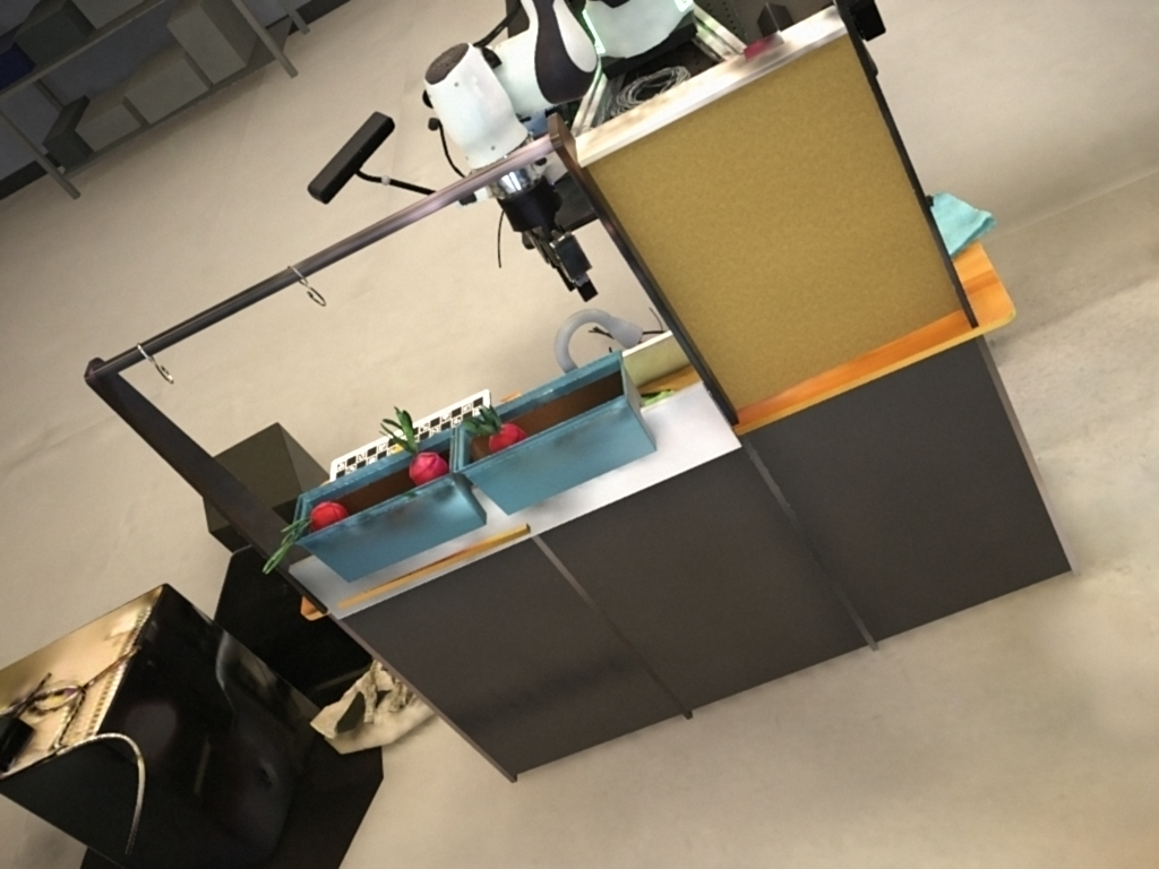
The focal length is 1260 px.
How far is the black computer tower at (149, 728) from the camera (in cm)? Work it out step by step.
Actual size ≈ 57.3 cm
Opposite edges: (28, 655), (288, 812)
Apparent size = √((288 - 28)² + (812 - 655)²) = 304 px
Depth = focal length · actual size / apparent size = 1260 · 57.3 / 304 = 237.5 cm
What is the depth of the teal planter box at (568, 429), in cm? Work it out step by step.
Actual size ≈ 25.6 cm
Opposite edges: (466, 475), (641, 398)
Apparent size = √((641 - 466)² + (475 - 398)²) = 191 px
Depth = focal length · actual size / apparent size = 1260 · 25.6 / 191 = 168.9 cm
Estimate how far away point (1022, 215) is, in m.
2.574
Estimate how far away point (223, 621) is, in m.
2.711
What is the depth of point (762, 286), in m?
1.595
